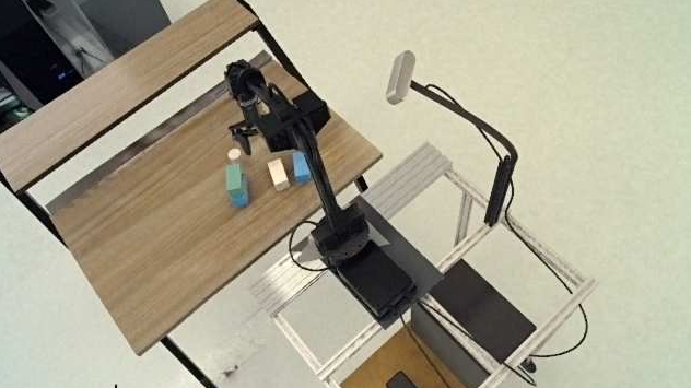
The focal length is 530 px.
**Is the spot at pixel (69, 105) nearer than 0.7 metres to the camera or not?**
No

**Is the green block located at (233, 184) nearer than 2.7 metres to the camera or not?**
Yes

**Is the spot at pixel (419, 351) nearer than 3.4 metres to the camera or not?**
Yes

**Is the natural wood block located at (274, 171) nearer than 2 metres to the camera or not?**
Yes

**Is the spot at pixel (278, 100) nearer than 1 metre to the camera or not?**
Yes

**Is the spot at pixel (130, 159) nearer than 0.6 metres to the camera or not?**
No

**I wonder if the spot at pixel (366, 286) is further away from the camera than the spot at pixel (323, 171).**
Yes

